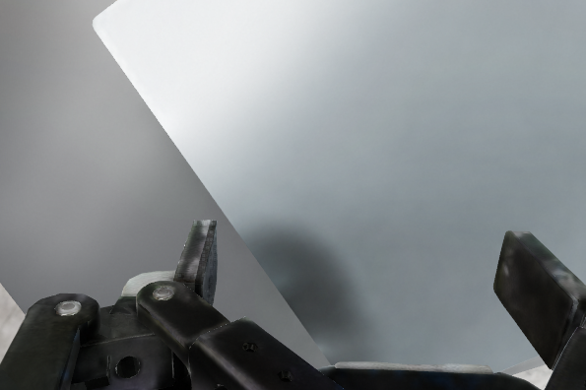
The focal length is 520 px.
(1) Can you tell me the distance from the gripper's fingers to the spot at pixel [218, 133]?
Solution: 0.170m
(2) Is the spot at pixel [408, 283] left or right of the robot hand?
Solution: right
(3) Side offset from my fingertips to the spot at pixel [552, 158]?
Solution: 0.141m to the right
(4) depth of the spot at pixel [408, 283]
Solution: 0.347m
